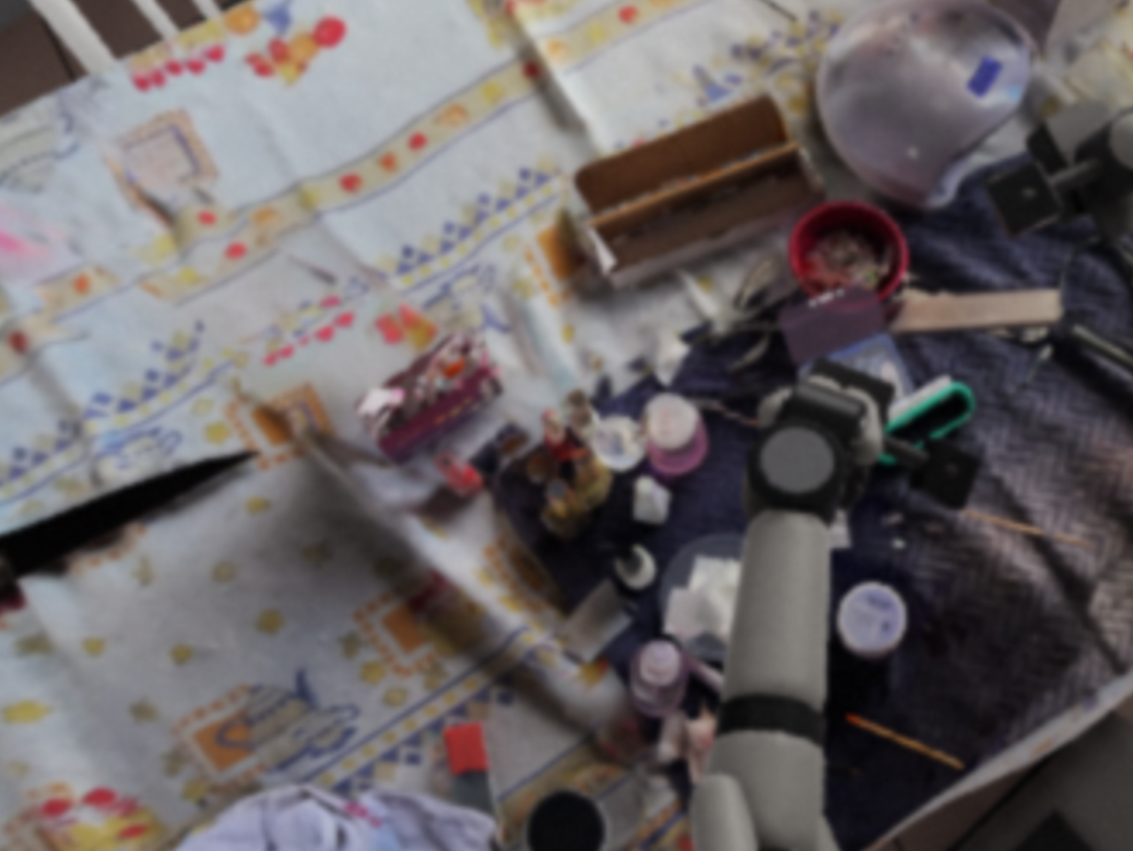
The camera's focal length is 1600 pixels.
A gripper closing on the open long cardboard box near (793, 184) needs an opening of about 0.11 m.
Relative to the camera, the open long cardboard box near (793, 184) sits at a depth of 1.42 m.
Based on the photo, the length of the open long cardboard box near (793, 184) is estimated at 0.20 m.
